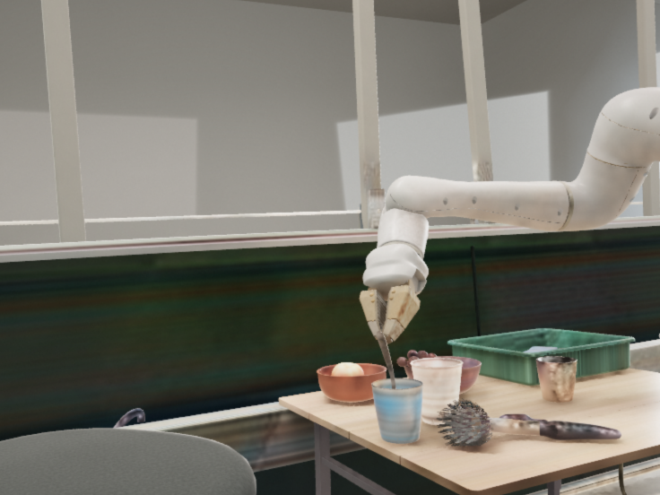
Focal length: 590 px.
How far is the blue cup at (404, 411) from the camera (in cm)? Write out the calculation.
True size ≈ 7.1 cm
Endpoints: (375, 411), (421, 411)
Size in the image = 421 − 375 = 46 px
Distance = focal length × true size / size in the image = 590 × 7.1 / 46 = 91.1 cm
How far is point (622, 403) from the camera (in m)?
1.081
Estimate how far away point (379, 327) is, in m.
0.920
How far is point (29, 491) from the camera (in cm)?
65.5
